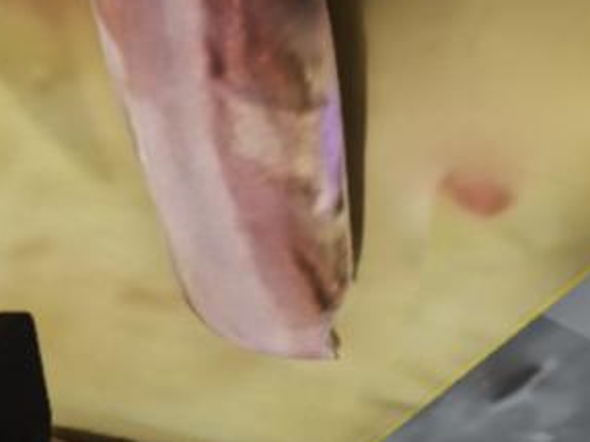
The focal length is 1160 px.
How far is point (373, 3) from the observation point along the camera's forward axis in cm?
16.8

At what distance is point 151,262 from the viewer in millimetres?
211

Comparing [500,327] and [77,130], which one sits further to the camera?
[500,327]

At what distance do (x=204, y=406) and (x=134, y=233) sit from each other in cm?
5.4

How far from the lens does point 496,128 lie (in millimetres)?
186

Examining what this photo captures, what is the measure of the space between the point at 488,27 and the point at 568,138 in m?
0.028

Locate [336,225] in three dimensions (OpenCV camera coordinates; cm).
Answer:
(0.7, 0.1, 18.6)

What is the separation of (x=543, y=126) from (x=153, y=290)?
0.078 m

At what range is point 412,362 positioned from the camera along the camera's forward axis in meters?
0.234

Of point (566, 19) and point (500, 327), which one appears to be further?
point (500, 327)

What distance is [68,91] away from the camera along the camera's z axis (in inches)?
7.12

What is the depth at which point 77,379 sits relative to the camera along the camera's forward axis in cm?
23.7

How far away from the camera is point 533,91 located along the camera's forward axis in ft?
0.591

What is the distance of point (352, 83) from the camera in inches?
7.06

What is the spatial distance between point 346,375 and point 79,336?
2.08 inches

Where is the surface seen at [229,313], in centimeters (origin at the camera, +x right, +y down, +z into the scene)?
(-1.1, 1.6, 20.6)

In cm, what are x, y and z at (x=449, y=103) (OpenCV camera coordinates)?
(2.4, -1.9, 18.2)

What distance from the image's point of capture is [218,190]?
0.590 ft

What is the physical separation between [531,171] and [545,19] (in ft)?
0.106

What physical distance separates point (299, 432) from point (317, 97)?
11.0cm
